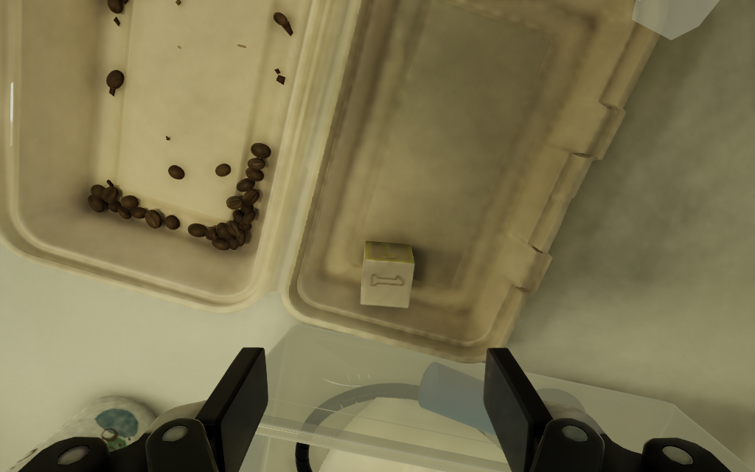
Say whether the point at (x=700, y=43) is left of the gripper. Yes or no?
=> no
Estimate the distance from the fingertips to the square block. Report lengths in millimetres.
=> about 89 mm
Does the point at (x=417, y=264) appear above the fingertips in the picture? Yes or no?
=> yes
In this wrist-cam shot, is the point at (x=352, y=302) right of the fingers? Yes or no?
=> no
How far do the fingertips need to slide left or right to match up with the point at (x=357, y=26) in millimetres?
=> 9 mm to the left
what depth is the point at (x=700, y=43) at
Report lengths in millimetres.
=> about 224 mm
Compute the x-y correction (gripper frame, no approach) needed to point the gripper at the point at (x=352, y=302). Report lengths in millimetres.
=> 15 mm to the left and 23 mm down
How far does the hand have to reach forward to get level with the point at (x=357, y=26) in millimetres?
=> about 74 mm
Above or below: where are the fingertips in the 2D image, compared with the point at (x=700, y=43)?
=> below
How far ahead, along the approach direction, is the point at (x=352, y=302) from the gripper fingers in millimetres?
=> about 111 mm
